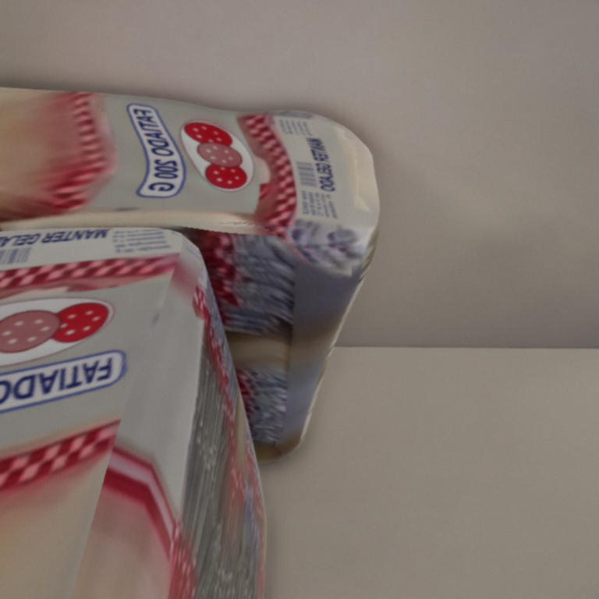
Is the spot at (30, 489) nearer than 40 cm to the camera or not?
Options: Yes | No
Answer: Yes
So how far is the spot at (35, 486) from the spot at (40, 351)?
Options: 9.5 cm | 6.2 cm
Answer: 6.2 cm
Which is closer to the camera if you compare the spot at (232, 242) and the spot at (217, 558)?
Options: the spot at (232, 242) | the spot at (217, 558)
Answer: the spot at (217, 558)
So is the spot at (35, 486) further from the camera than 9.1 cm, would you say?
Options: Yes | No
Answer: Yes
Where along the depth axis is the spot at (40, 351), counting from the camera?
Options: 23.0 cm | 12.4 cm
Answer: 23.0 cm
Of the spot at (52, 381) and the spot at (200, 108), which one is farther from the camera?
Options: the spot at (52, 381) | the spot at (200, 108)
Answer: the spot at (200, 108)
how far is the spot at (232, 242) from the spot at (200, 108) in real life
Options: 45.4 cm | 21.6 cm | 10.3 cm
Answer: 10.3 cm
